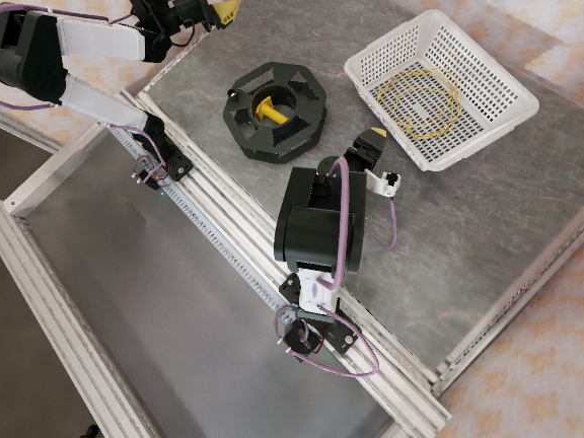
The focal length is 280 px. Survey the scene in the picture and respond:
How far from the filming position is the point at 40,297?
2.503 ft

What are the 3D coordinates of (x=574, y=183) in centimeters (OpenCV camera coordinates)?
(62.8, -8.1, 64.9)

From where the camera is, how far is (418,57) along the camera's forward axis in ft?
2.536

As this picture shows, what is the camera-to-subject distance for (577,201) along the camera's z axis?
2.098 ft

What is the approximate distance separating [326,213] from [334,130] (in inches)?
20.54

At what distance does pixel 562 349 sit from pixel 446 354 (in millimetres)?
186

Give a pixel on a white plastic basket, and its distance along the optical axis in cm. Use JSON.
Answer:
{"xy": [423, 43], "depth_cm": 74.3}

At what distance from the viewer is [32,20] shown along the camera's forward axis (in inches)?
15.70

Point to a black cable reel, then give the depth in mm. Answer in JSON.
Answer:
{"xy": [264, 141], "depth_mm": 699}

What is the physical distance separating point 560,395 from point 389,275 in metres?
0.312

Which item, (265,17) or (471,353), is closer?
(471,353)

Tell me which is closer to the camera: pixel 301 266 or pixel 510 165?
pixel 301 266

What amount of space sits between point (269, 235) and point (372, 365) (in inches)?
14.80

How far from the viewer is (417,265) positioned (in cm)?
65.1

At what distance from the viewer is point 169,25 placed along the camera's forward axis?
619 millimetres

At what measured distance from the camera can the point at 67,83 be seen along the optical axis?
47.6 centimetres

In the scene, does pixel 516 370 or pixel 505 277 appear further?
pixel 505 277

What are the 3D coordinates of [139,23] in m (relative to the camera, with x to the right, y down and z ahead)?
(-0.341, -0.435, 0.613)

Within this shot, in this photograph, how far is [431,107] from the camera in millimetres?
734
